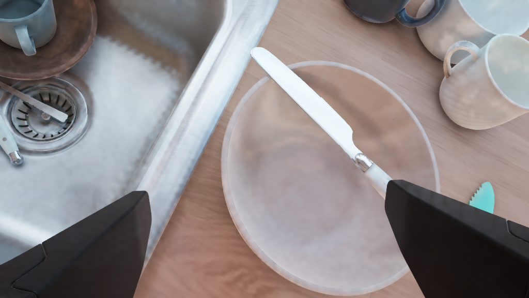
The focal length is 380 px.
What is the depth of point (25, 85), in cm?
52.8
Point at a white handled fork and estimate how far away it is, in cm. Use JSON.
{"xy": [6, 134], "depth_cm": 48.4}
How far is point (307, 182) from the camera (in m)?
0.38
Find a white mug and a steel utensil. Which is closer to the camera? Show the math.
White mug: pixel (495, 88), depth ≈ 38.6 cm
Steel utensil: pixel (44, 108), depth ≈ 53.1 cm
Compare the depths: 38.6 < 53.1
Closer: white mug
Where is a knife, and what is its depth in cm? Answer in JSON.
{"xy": [284, 76], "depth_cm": 31.4}
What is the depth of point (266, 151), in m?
0.38
